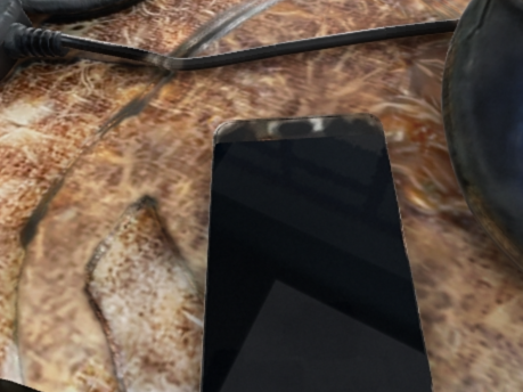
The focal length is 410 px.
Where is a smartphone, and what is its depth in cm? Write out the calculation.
Location: (321, 337)
Opposite edges: (203, 305), (417, 305)
Apparent size = 417 − 203 = 214 px
Physical size ≈ 7.1 cm
Distance from the camera = focal length × physical size / apparent size = 410 × 7.1 / 214 = 13.6 cm
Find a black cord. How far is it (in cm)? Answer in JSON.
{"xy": [403, 32], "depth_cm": 19.6}
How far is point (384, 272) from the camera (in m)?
0.138
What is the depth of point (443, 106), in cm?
14.5
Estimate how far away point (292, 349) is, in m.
0.128
